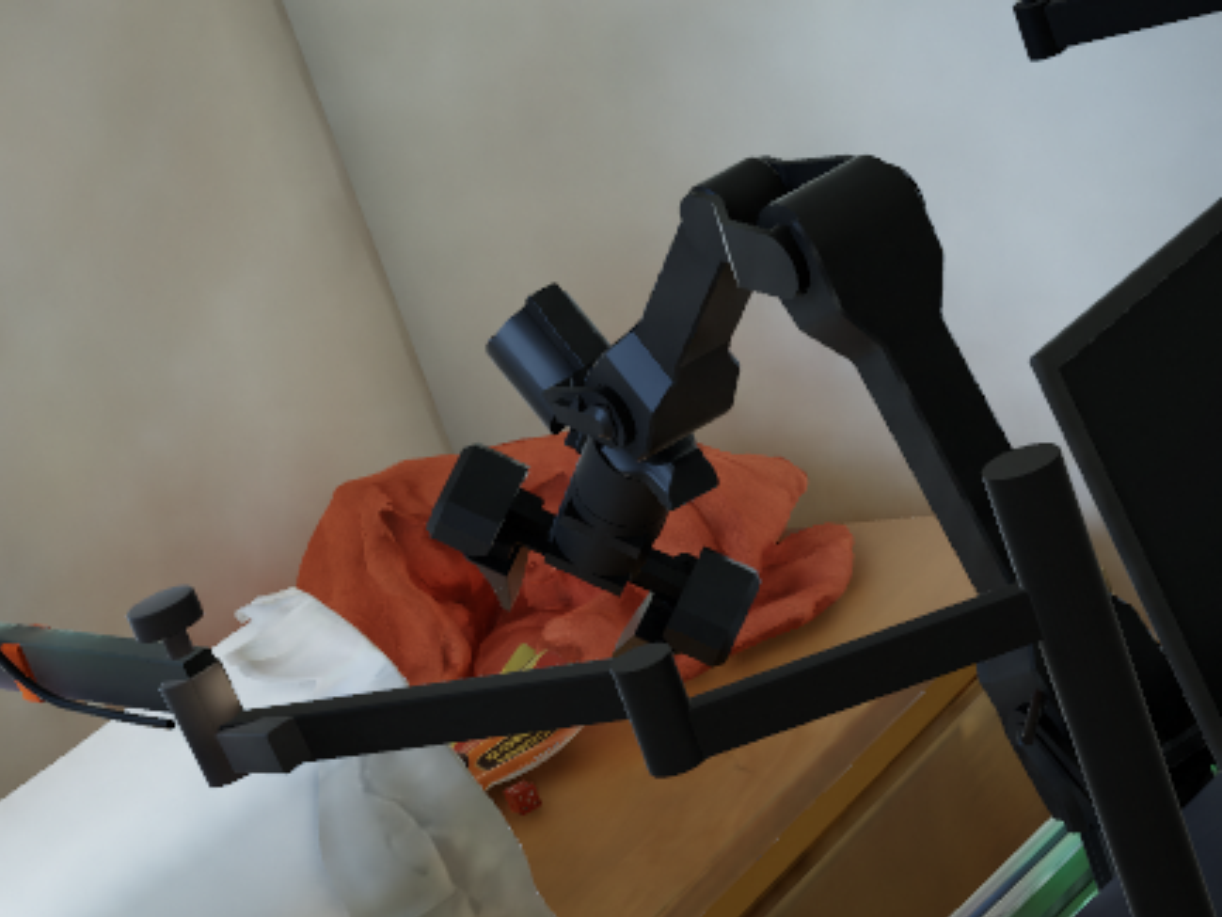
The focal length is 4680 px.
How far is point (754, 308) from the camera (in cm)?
309.6
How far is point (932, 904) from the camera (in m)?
2.772
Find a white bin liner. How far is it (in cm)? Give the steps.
Pixel: (464, 909)
Edges: (350, 913), (510, 829)
Span in the image = √((510 - 350)² + (913 - 829)²) = 181 px
True span ≈ 10.1 cm
Depth = focal length · true span / span in the image = 4680 · 10.1 / 181 = 261.1 cm
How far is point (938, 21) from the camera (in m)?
2.905
